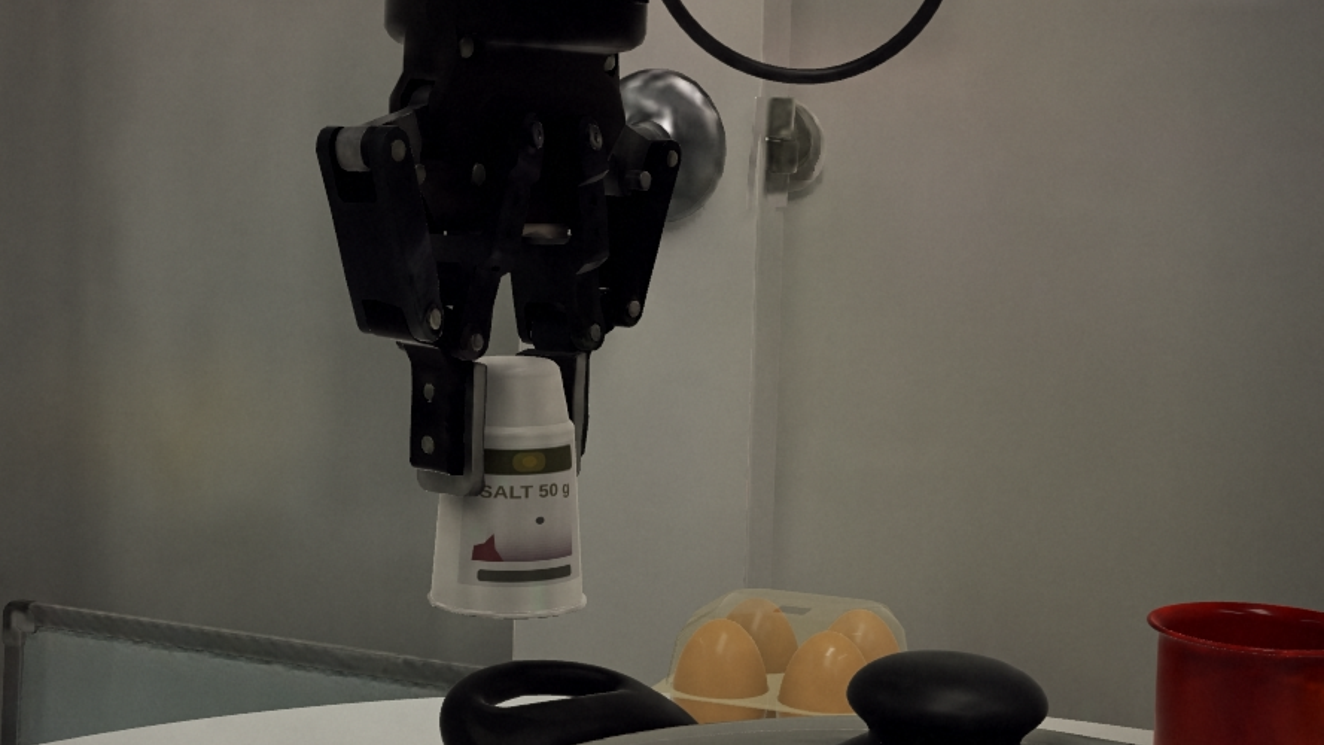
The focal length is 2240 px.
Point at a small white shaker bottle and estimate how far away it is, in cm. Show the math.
Pixel: (514, 529)
Opposite edges: (507, 356), (507, 619)
Apparent size = 619 - 356 = 263 px
True size: about 7.3 cm
Depth = focal length * true size / apparent size = 2240 * 7.3 / 263 = 62.2 cm
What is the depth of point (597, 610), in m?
1.41
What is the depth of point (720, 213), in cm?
134.0
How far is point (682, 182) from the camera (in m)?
1.34
